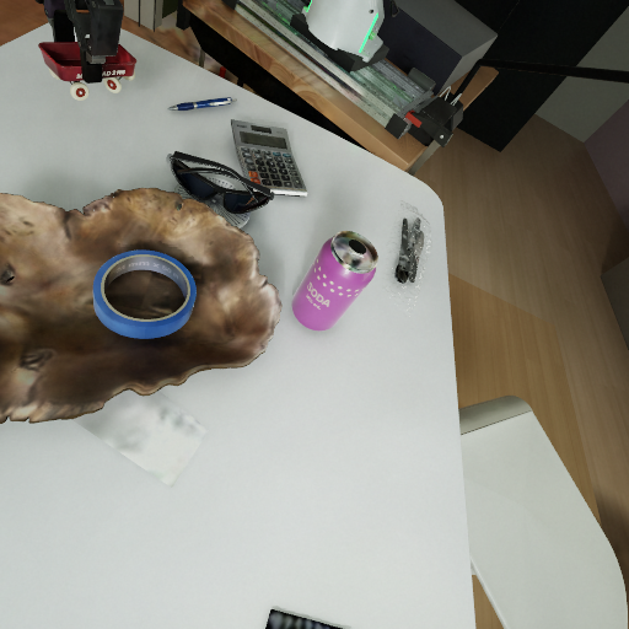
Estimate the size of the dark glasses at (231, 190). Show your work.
Physical size ≈ 12.8 cm
Opposite edges: (170, 166), (266, 204)
Apparent size = √((266 - 170)² + (204 - 166)²) = 103 px
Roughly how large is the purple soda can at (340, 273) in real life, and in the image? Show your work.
Physical size ≈ 12.7 cm
Opposite edges: (308, 328), (363, 236)
Apparent size = √((363 - 308)² + (328 - 236)²) = 107 px
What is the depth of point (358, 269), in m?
0.38
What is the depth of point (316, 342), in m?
0.47
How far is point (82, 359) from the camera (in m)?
0.32
